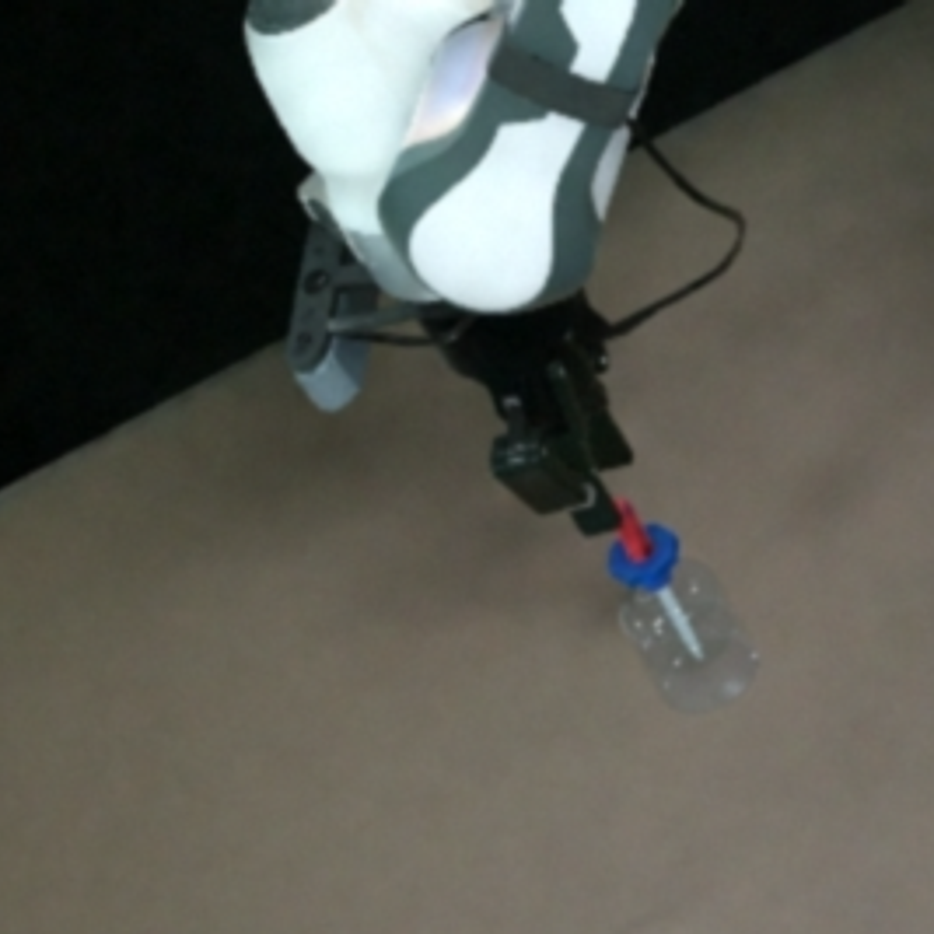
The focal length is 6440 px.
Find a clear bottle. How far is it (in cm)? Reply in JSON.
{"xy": [690, 603], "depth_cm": 321.0}
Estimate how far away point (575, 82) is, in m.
2.792
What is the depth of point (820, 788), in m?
3.188
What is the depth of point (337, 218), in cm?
303.7
